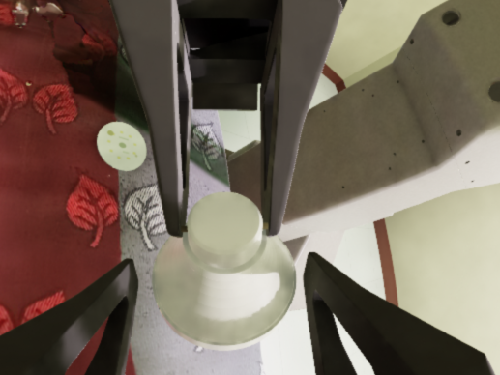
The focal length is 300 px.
<question>What's the straight-line gap from fingertip to the pale green disc at [115, 140]? Round it.</question>
<answer>The pale green disc at [115, 140] is located 9 inches from the end effector's fingertips.</answer>
<question>What is the current distance between the fingertips and point [24, 207]? Round it.</question>
<answer>The straight-line distance between the gripper tips and point [24, 207] is 8 inches.</answer>
<question>Before grasping point [411, 50], should you move the gripper right? True or false?</question>
<answer>true</answer>
<question>Figure out the three-component gripper-frame offset to point [55, 43]. Round it.</question>
<answer>The three-part move needed to put the fingertips on point [55, 43] is 7 inches left, 3 inches up and 9 inches forward.</answer>
<question>How far does the hand need to go straight ahead to be even with point [411, 50]? Round it.</question>
<answer>For the fingertips to be even with point [411, 50], the arm must advance 12 inches.</answer>
